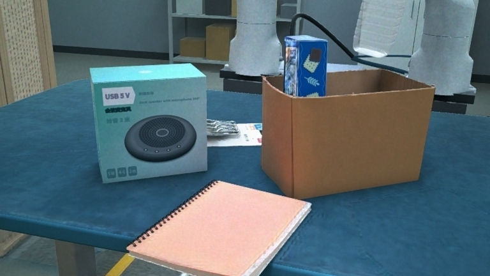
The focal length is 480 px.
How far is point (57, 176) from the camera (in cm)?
73.2
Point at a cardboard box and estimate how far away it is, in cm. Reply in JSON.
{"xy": [355, 133], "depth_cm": 67.3}
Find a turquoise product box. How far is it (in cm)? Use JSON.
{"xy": [140, 108], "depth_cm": 68.8}
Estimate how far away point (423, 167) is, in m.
0.797
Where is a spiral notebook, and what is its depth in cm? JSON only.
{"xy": [214, 224], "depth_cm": 59.2}
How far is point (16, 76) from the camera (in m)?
1.738
